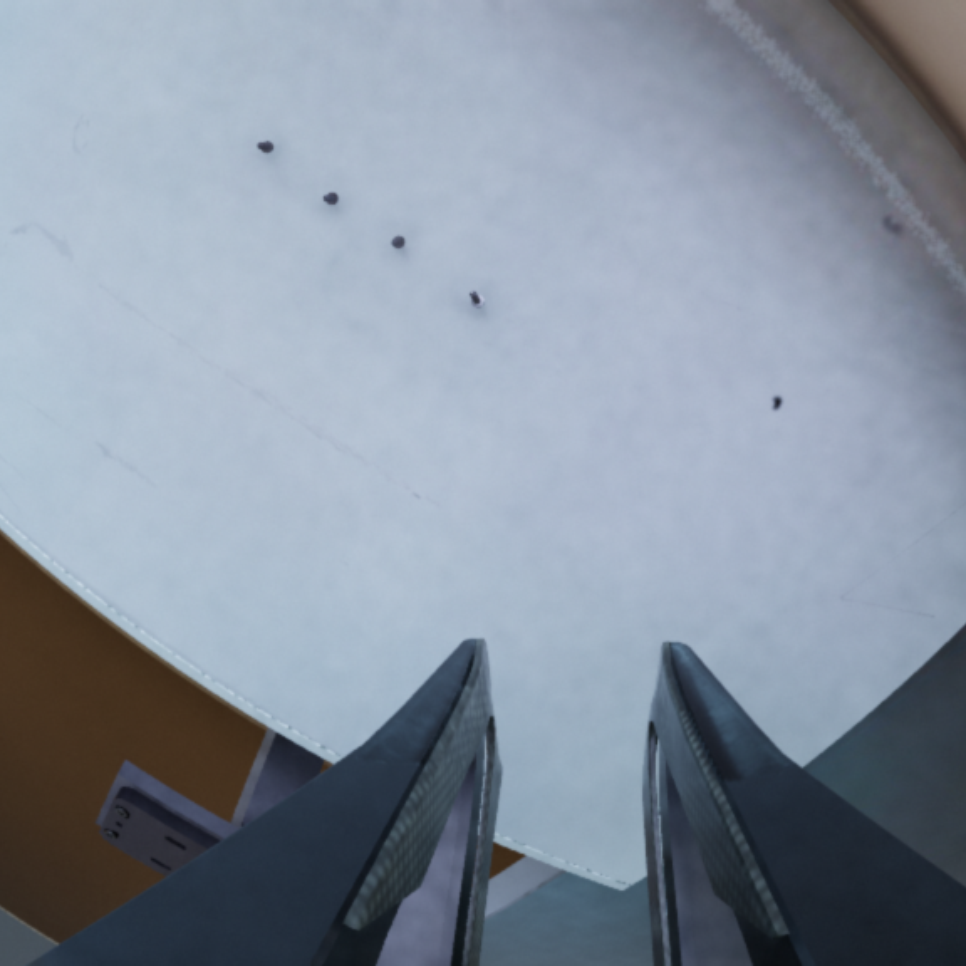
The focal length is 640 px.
**Question:** How far left/right must the TCP travel to sit in line with the spot at pixel (270, 753)? Round it.
**Answer:** Left by 21 centimeters.

**Question:** How far forward until the jaws are level with the spot at pixel (274, 745)? Round it.
**Answer:** 19 centimeters.

**Question:** For the spot at pixel (140, 794), give the up-or-down offset from the gripper's boresight in the wrist image. Round it.
**Answer:** Down by 22 centimeters.

**Question:** Could you tell me how far to the left or right the spot at pixel (274, 745) is from the fingers? Round it.
**Answer:** Left by 21 centimeters.

**Question:** The spot at pixel (270, 753) relative to the end effector axis, up/down, as seen from the wrist camera? Round it.
**Answer:** Down by 28 centimeters.

